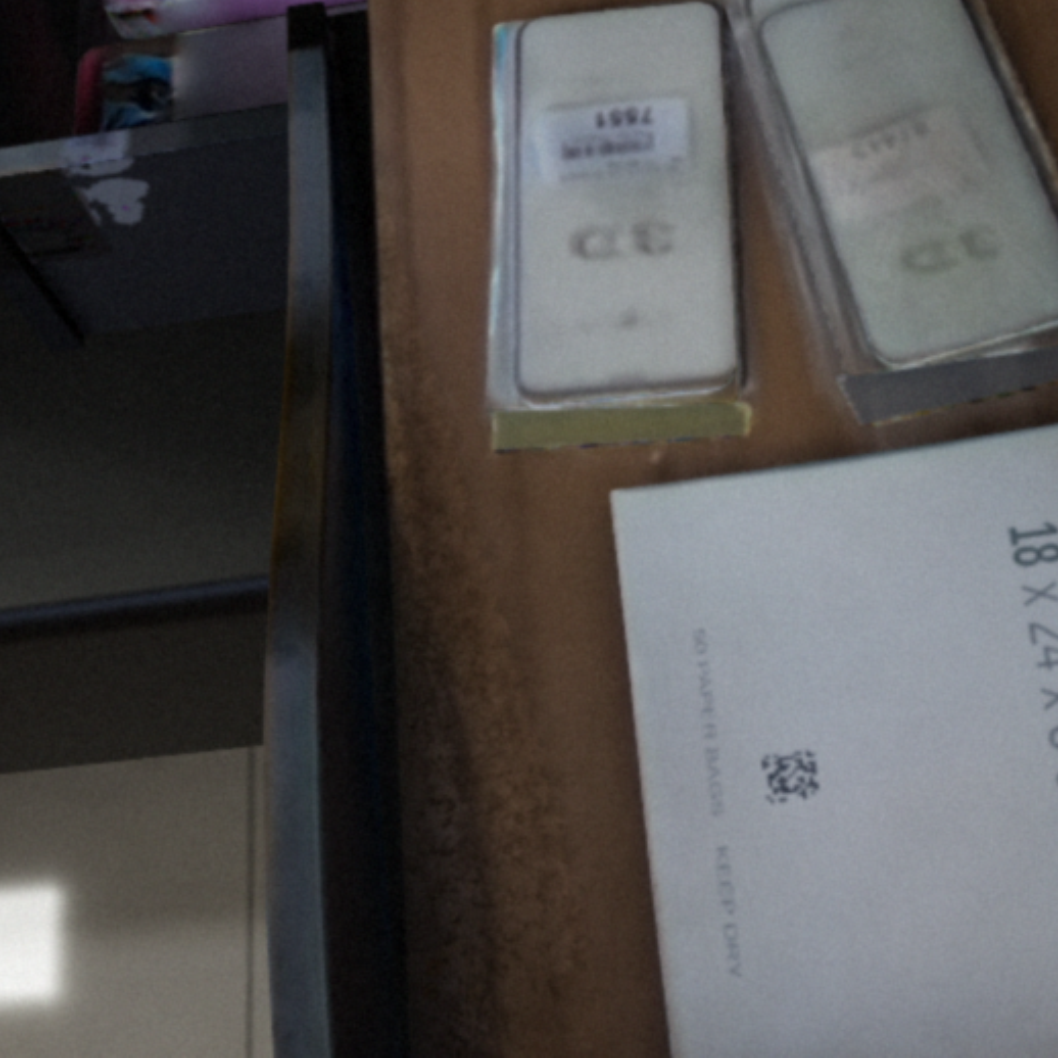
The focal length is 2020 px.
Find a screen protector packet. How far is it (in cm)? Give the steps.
Pixel: (595, 252)
Opposite edges: (517, 207), (728, 198)
Span in pixels = sqrt((728 - 517)**2 + (207 - 198)**2) = 211 px
True span ~ 6.8 cm
Depth = focal length * true span / span in pixels = 2020 * 6.8 / 211 = 65.1 cm
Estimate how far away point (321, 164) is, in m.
0.659
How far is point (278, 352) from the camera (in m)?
1.144
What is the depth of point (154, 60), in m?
0.888
